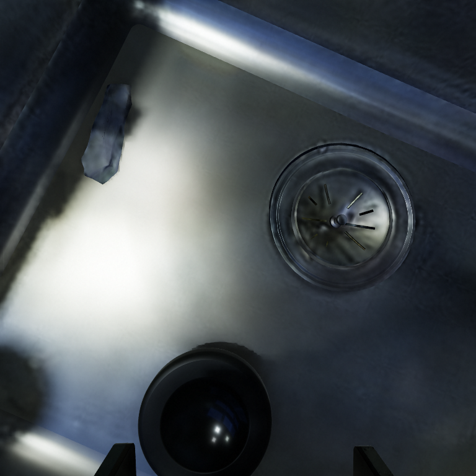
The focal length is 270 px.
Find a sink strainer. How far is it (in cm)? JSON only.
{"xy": [361, 227], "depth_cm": 23.6}
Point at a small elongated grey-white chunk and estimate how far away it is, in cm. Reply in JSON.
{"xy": [100, 159], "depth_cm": 21.4}
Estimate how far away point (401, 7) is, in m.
0.17
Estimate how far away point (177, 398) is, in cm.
18.8
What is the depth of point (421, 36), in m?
0.18
